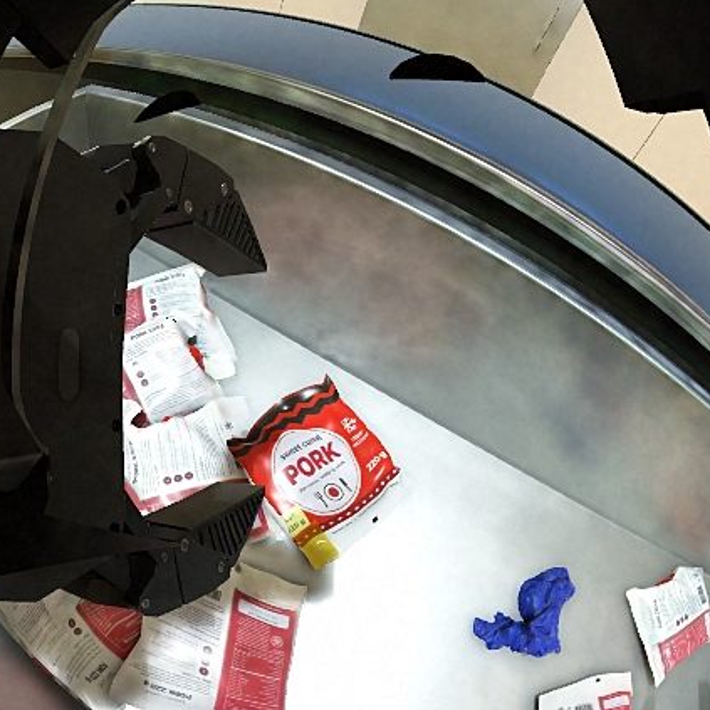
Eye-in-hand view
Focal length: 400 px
Input: Estimate how far from the lens the blue cloth at pixel (521,635) is. Answer in m. Just the number.
Output: 0.301
Input: what depth is the spot at (405,339) at
Answer in m. Just the number.
Output: 0.392
Input: The spot at (296,294) and the packet at pixel (76,642): which of them is farther from the lens?
Output: spot at (296,294)
Input: For this image, is the spot at (276,373) less than 0.2m away from the camera? Write 1 for yes and 0 for no.
Output: 0
Input: Give an estimate of the distance between the spot at (474,428) and the spot at (296,294). Answer in m. Just the number.
Output: 0.247
Input: what is distance of the spot at (272,642) to the camera
Answer in m. Just the number.
Output: 0.274
